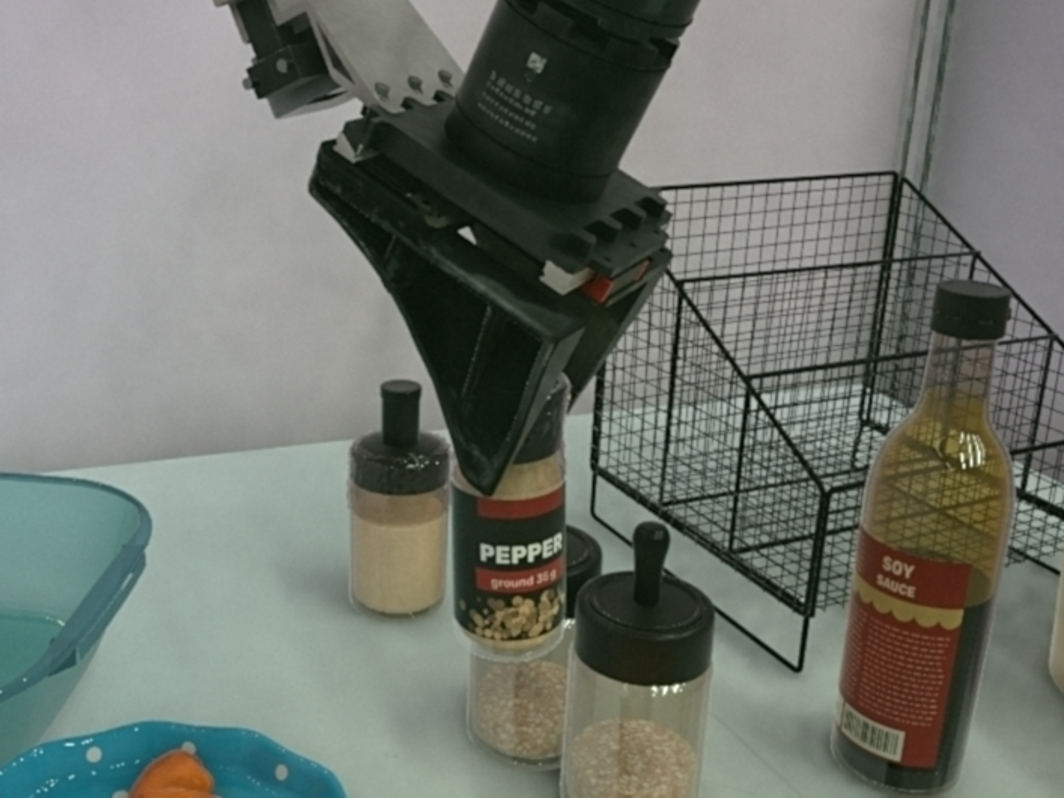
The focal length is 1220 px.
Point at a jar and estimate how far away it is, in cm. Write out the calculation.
Location: (416, 580)
Edge pixels: (349, 565), (448, 567)
Span in pixels = √((448 − 349)² + (567 − 565)²) = 99 px
Physical span ≈ 6.0 cm
Distance = focal length × physical span ÷ span in pixels = 1220 × 6.0 ÷ 99 = 73.9 cm
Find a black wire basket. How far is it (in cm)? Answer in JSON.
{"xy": [816, 575], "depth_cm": 66.4}
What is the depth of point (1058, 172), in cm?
99.6
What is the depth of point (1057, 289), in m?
1.008
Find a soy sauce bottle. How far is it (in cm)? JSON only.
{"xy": [899, 664], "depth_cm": 56.6}
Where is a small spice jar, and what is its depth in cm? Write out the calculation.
Location: (525, 544)
Edge pixels: (451, 568), (565, 568)
Span in pixels = 565 − 451 = 114 px
Physical span ≈ 4.1 cm
Distance = focal length × physical span ÷ span in pixels = 1220 × 4.1 ÷ 114 = 43.9 cm
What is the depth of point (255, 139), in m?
0.924
